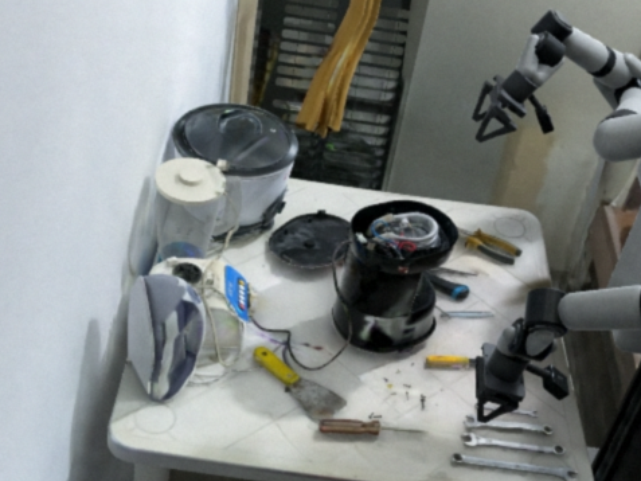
Query: How far is it from the yellow putty knife at pixel (311, 399) over to the spot at (337, 168)?
Result: Roughly 5.2 feet.
Query: How far is it from the spot at (292, 66) over to the clear blender jug at pixel (199, 223)?
Result: Roughly 4.3 feet.
Query: How far is it from the spot at (239, 329) over to the black rack at pixel (354, 160)?
Result: Roughly 5.1 feet.
